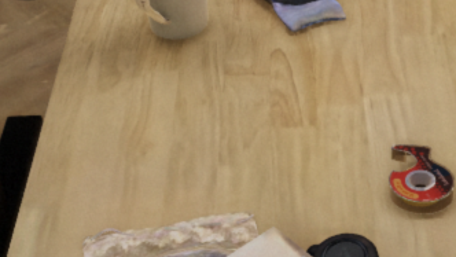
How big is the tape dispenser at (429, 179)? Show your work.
Physical size ≈ 6.4 cm
Edge pixels: (389, 179), (454, 179)
Size in pixels = 454 − 389 = 65 px
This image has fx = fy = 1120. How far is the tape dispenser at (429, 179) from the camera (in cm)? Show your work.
Depth = focal length × physical size ÷ size in pixels = 1120 × 6.4 ÷ 65 = 110.3 cm
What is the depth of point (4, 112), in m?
2.290
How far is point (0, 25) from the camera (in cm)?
254.0
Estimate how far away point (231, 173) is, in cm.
112.5
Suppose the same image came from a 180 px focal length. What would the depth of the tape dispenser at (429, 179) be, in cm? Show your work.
Depth = focal length × physical size ÷ size in pixels = 180 × 6.4 ÷ 65 = 17.7 cm
